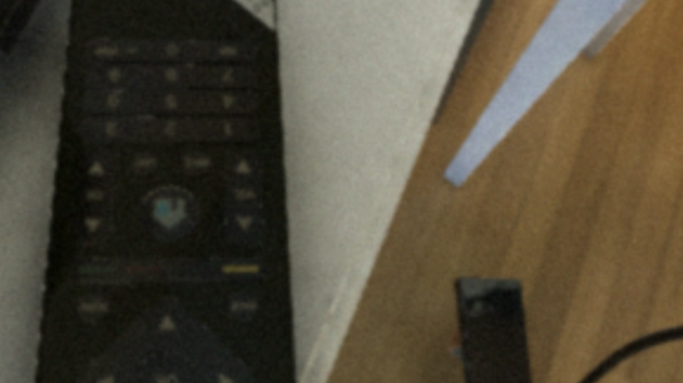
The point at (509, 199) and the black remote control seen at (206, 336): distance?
Around 872 millimeters.
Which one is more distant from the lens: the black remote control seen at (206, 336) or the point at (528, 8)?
The point at (528, 8) sits farther back.
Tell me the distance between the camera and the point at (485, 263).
872 millimeters, roughly.
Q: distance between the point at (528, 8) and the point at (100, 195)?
About 1120 millimeters.
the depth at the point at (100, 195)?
Close to 112 millimeters.
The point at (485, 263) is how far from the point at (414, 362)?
I'd say 197 millimeters.
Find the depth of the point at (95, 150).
I'd estimate 116 millimeters.
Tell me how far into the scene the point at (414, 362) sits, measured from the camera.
I'd estimate 778 millimeters.
